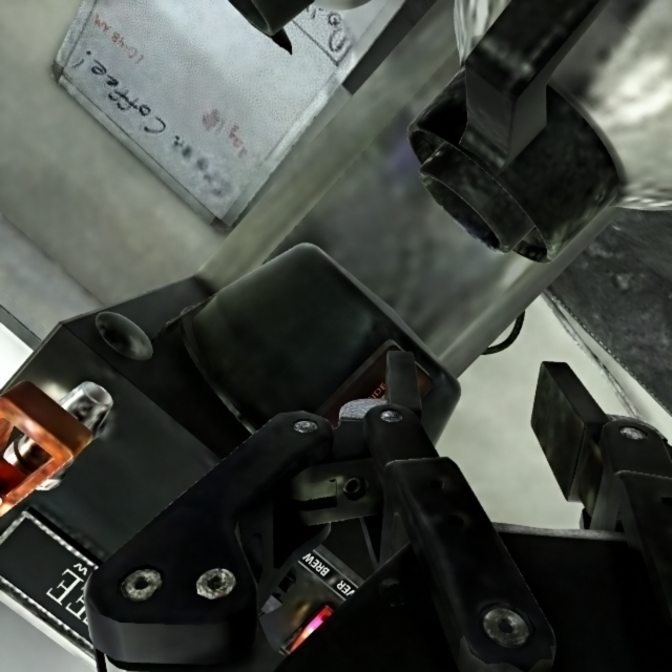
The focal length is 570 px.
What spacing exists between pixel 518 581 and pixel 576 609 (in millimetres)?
12

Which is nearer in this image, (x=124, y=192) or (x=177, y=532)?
(x=177, y=532)

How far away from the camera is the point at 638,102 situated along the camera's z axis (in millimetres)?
221

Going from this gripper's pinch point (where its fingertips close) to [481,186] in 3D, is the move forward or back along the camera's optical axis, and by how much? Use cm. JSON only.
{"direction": "forward", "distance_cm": 8.9}

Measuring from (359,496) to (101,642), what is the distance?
5.9 centimetres

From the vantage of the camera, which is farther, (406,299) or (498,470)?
(498,470)

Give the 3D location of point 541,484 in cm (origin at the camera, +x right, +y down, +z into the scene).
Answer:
(27.9, 20.2, 77.8)

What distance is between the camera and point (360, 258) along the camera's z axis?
1.383 ft

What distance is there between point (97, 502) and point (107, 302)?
1.846ft

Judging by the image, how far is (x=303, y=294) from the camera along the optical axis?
268 millimetres

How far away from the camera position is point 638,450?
114 mm

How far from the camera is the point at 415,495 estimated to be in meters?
0.091

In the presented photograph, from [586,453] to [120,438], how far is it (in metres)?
0.171

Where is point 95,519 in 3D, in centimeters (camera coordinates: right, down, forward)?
(-9.7, 7.4, 23.1)

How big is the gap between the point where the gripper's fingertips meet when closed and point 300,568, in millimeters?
121

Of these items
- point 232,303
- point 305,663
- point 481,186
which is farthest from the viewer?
point 232,303

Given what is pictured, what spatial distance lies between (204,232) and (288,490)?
650 millimetres

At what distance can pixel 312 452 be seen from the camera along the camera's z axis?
0.112 m

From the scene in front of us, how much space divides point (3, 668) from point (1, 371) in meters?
0.251

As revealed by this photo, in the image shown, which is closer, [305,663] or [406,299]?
[305,663]

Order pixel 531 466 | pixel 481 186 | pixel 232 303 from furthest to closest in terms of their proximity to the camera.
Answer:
pixel 531 466 → pixel 232 303 → pixel 481 186

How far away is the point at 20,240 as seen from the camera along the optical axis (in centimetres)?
70.3

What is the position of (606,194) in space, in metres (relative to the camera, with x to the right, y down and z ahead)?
(0.122, -0.064, 0.258)

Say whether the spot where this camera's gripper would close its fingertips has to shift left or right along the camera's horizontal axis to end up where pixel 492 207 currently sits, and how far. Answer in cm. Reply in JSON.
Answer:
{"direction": "right", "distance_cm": 3.1}

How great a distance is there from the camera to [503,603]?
0.236ft

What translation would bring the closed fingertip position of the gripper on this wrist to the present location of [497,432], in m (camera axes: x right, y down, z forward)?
(0.176, 0.115, 0.598)

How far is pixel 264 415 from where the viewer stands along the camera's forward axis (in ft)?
0.830
